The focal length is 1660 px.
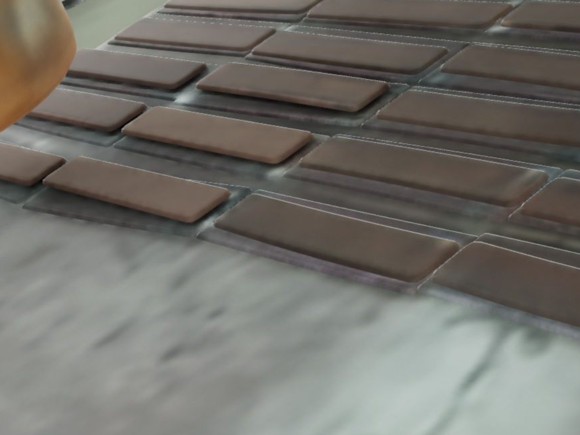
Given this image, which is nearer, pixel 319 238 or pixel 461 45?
pixel 319 238

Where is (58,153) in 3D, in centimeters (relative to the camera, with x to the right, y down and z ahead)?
(-5.8, -1.6, 41.7)

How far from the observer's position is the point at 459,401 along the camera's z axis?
0.259m

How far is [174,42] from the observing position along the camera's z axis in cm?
45.3

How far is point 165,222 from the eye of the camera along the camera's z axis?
355 mm

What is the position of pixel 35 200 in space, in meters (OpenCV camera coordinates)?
(-0.060, -0.004, 0.393)

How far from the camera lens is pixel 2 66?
13.47 inches

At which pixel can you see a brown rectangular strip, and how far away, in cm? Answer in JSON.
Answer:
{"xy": [352, 94], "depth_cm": 37.2}

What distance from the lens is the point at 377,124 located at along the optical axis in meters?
0.358

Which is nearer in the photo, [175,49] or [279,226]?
[279,226]

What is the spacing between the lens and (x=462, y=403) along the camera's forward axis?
0.846 feet

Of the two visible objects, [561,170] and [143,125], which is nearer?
[561,170]

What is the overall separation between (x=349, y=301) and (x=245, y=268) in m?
0.033

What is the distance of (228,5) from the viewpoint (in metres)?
0.463

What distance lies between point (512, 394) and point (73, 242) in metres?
0.140

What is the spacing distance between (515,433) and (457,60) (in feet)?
0.461

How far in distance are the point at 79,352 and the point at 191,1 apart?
18.2 centimetres

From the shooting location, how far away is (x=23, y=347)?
1.085 feet
